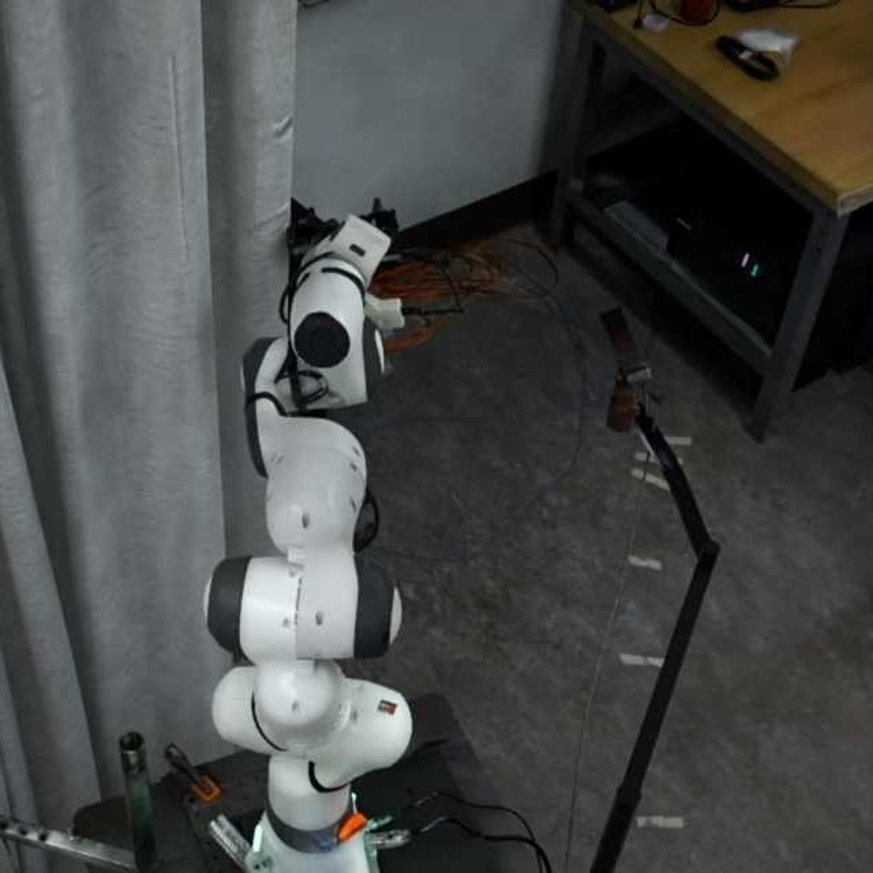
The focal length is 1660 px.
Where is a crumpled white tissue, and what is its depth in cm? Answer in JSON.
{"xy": [750, 40], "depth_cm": 381.6}
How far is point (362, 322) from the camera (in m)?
2.08
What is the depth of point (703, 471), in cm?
399.7
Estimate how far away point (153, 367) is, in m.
2.27
